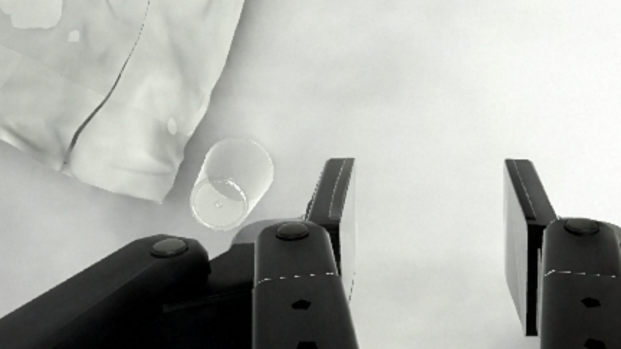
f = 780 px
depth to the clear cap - 27.3cm
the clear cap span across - 2.4cm
